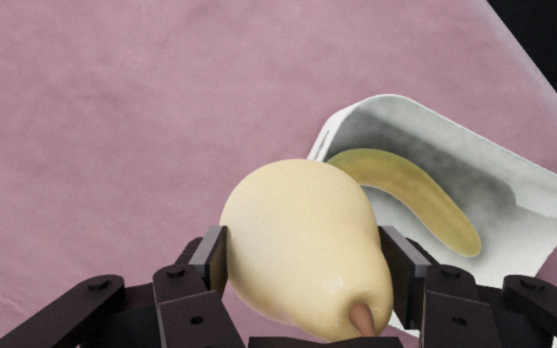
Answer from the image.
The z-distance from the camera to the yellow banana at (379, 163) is 29.8cm.
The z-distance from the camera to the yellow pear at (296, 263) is 9.4cm.
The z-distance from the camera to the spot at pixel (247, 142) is 33.2cm.
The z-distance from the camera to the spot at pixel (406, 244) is 11.0cm.
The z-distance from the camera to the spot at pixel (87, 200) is 34.3cm.
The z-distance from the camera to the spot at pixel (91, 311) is 7.1cm.
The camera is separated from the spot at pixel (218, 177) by 33.9cm.
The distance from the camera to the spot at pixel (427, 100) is 32.5cm.
